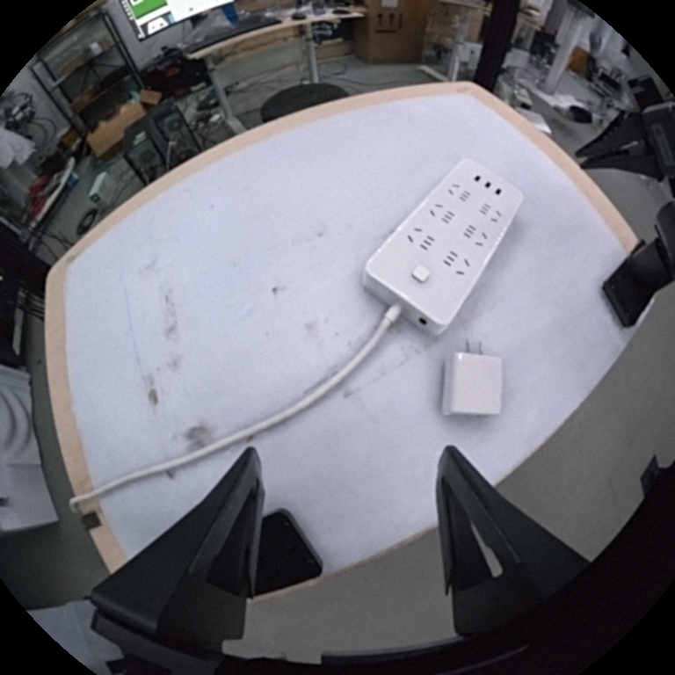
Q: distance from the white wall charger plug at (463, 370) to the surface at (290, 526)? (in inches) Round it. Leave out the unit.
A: 7
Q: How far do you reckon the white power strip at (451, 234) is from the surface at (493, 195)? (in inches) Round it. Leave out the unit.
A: 3
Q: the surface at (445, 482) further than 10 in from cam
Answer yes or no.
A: no
